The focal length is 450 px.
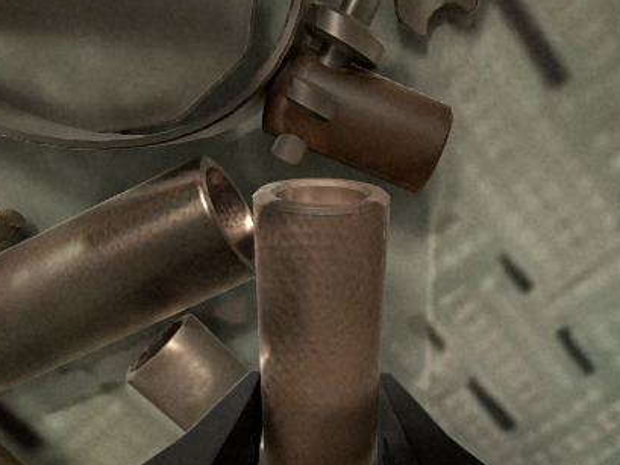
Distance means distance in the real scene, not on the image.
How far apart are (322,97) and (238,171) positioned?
49 millimetres

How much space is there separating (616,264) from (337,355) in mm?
111

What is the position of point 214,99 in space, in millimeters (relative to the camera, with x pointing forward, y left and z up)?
(141, 28, 40)

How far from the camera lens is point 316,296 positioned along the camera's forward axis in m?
0.086

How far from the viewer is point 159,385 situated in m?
0.137

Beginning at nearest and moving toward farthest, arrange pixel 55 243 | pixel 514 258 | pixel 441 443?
pixel 441 443 < pixel 55 243 < pixel 514 258

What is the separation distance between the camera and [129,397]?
0.169m

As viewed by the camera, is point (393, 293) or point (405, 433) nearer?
point (405, 433)

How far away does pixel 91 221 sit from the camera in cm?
12.7

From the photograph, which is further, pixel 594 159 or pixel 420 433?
pixel 594 159

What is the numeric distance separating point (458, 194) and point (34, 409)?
17.0cm

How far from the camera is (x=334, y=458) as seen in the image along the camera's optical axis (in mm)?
98

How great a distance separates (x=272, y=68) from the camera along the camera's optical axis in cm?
10.6

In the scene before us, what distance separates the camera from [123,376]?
16.9cm

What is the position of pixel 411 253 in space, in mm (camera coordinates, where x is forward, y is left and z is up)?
(153, -36, -7)

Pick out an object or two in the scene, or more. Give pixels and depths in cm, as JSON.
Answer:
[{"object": "brown metal socket", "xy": [329, 224], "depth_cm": 8.2}]

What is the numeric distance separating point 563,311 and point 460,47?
0.311ft

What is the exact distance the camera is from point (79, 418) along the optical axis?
0.566 ft
